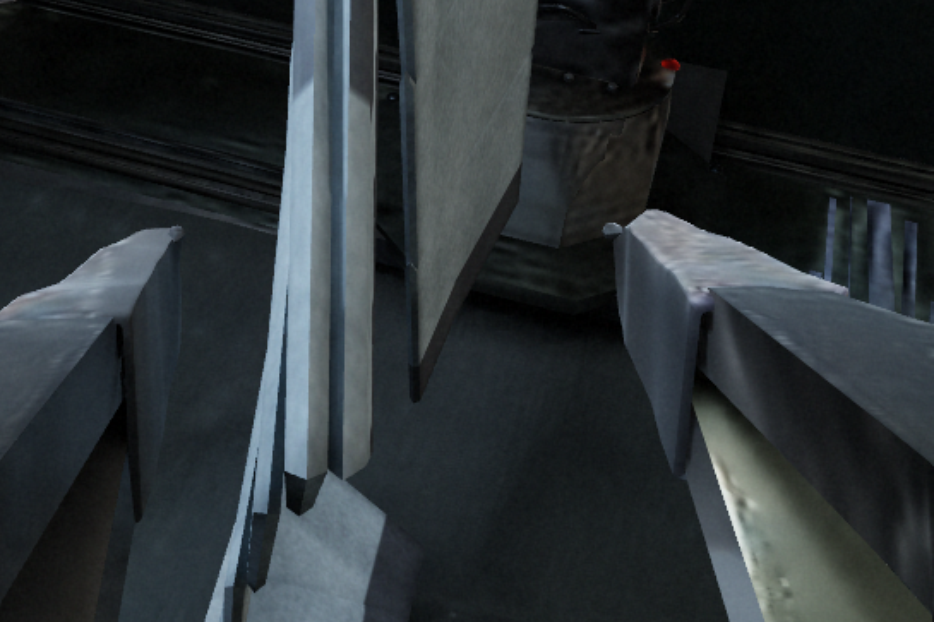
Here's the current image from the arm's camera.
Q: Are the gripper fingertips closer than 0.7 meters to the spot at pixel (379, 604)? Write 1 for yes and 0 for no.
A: 1
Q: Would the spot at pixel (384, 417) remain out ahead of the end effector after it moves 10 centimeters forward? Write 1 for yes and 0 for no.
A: 1
